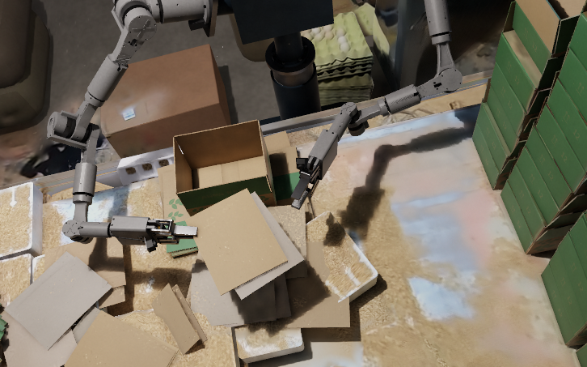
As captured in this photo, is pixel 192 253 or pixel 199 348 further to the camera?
pixel 192 253

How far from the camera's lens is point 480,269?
1.527 m

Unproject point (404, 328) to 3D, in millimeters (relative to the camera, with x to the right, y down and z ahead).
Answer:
(293, 382, 1470)

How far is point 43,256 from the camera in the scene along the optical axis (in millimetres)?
1632

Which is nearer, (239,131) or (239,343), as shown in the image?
(239,343)

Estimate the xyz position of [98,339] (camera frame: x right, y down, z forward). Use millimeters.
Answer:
(-507, 405, 1444)

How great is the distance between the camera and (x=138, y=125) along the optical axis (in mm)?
2486

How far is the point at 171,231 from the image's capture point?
4.564 ft

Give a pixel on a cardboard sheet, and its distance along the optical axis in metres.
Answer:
(241,292), 1.325 metres

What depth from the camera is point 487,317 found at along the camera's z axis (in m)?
1.462

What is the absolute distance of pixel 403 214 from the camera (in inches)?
64.38

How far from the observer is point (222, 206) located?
144.3cm

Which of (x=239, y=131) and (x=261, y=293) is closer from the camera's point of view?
(x=261, y=293)

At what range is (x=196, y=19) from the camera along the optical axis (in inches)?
60.24

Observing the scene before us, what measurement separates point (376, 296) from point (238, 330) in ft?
1.256

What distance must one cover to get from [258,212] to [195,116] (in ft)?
3.992

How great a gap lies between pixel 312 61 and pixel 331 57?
63.3cm

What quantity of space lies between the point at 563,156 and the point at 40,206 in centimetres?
151.8
